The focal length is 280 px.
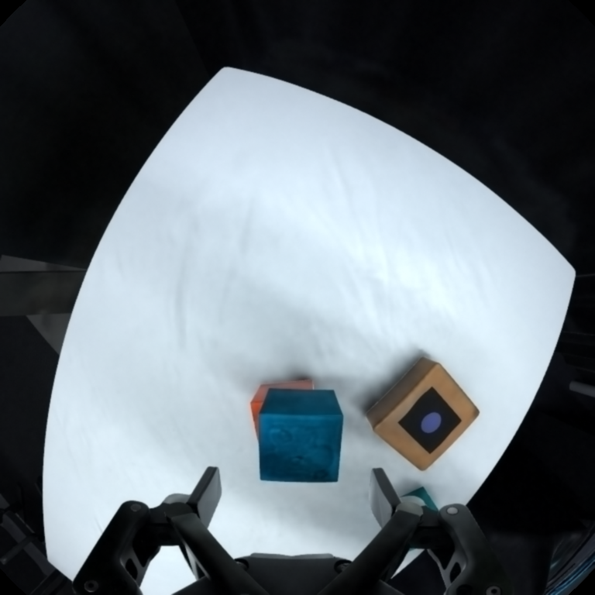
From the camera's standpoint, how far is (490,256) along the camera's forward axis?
0.268 metres

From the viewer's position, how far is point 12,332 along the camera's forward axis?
1053 mm

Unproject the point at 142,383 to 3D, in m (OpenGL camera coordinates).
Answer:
(-0.179, -0.099, -0.274)

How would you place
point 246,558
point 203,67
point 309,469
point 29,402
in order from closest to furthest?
1. point 246,558
2. point 309,469
3. point 203,67
4. point 29,402

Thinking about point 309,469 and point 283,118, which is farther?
point 283,118

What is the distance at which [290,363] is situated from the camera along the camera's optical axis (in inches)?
10.67

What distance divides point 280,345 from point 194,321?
0.093 meters

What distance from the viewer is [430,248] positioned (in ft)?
0.885

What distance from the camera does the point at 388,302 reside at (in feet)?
0.885

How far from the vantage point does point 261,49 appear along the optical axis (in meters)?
0.420

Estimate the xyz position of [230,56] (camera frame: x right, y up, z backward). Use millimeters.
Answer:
(-172, 617, -508)

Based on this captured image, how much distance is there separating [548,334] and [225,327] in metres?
0.413

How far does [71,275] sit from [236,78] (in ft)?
2.563

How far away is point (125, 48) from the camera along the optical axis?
0.322 metres

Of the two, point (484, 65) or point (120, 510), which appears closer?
point (120, 510)

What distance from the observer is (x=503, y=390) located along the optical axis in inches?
10.40

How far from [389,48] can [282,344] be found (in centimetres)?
50.7
